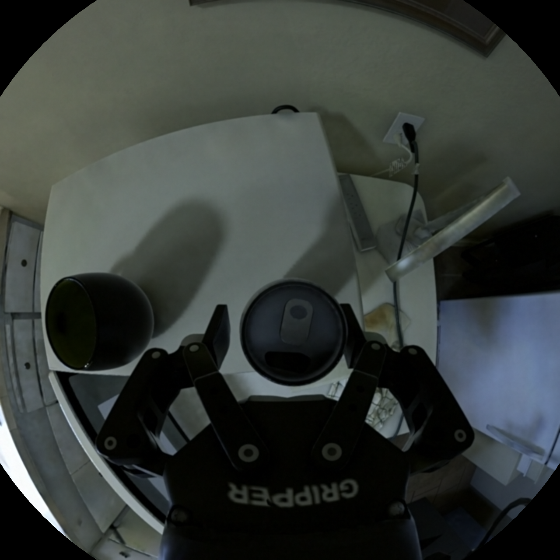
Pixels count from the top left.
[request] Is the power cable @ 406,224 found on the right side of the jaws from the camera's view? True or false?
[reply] True.
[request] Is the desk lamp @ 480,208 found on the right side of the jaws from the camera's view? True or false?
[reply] True.
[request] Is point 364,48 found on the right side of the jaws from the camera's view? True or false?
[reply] True.
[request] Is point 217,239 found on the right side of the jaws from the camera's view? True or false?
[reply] False.
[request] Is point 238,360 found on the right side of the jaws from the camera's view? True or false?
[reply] False.
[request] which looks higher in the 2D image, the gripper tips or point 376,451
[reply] The gripper tips are higher in the 2D image.
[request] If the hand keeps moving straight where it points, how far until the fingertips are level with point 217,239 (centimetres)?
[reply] 13.3 cm ahead.
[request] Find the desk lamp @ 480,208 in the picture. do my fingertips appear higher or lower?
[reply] In the picture, the fingertips appear lower than the desk lamp @ 480,208.
